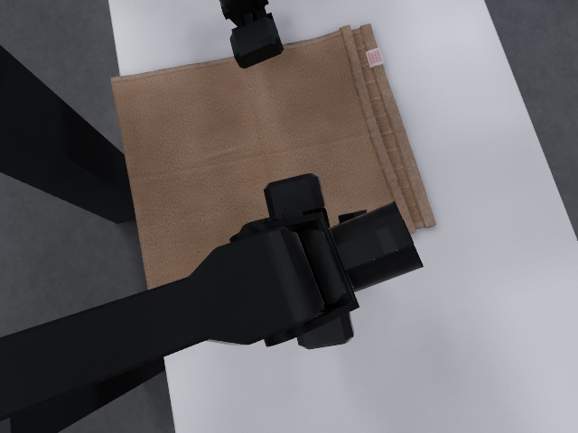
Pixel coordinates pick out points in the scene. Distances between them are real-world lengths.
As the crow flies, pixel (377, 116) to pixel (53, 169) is 27.5 inches.
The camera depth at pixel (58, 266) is 52.2 inches.
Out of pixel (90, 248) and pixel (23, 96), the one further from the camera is pixel (90, 248).
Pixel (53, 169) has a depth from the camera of 33.4 inches.
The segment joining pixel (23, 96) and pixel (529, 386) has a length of 36.5 inches.
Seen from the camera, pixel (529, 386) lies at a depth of 20.1 inches.
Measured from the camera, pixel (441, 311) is 20.8 inches away.
